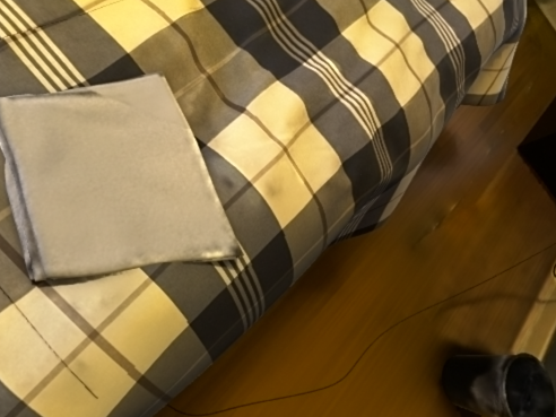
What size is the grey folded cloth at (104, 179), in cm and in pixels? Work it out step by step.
Physical size ≈ 20.3 cm
Edge pixels: (7, 194), (205, 164)
Size in the image = √((205 − 7)² + (194 − 164)²) = 200 px
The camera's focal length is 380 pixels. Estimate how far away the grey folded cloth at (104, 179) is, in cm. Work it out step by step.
Depth = focal length × physical size / size in the image = 380 × 20.3 / 200 = 38.6 cm
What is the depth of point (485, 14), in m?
0.768
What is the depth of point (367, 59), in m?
0.596
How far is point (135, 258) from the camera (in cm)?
38.5
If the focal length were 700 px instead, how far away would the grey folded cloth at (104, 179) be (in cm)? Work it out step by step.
Depth = focal length × physical size / size in the image = 700 × 20.3 / 200 = 71.0 cm
